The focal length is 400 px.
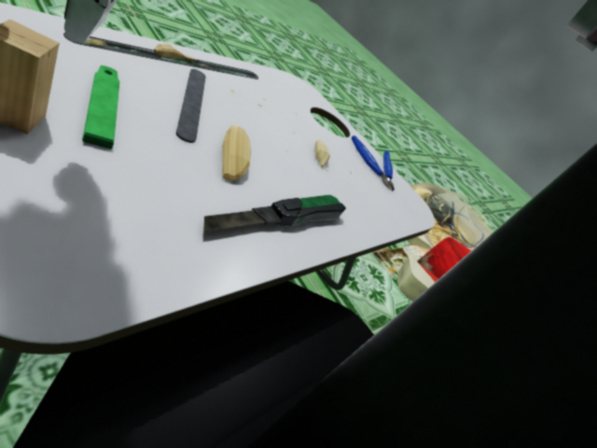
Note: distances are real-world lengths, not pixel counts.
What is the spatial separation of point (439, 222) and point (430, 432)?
1504mm

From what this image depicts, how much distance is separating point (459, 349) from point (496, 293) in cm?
4.2

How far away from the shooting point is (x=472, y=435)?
9.19 inches

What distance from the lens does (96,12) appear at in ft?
1.20

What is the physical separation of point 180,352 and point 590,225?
0.42 m

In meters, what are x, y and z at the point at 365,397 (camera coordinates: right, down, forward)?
(0.047, 0.123, 0.281)

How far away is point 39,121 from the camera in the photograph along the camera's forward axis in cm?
46.2

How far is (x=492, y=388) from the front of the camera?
0.22 m

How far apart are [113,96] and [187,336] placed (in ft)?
1.13

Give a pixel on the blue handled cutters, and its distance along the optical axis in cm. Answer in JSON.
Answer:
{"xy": [363, 153], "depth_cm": 90.6}

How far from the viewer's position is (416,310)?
251 mm

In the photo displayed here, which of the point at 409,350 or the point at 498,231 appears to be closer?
the point at 498,231

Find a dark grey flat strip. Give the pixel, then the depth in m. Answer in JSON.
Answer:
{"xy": [194, 81], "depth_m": 0.730}

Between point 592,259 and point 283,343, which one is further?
point 283,343

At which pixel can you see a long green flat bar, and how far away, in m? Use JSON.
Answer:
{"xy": [105, 87], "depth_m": 0.560}

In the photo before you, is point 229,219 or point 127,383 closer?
point 127,383

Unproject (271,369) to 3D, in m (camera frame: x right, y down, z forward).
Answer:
(-0.034, 0.188, 0.514)

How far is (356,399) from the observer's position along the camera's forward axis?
0.29 m

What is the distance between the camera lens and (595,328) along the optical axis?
188 mm

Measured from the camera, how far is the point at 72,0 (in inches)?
14.12

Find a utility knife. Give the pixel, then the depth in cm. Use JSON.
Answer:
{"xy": [325, 204], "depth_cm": 63.0}
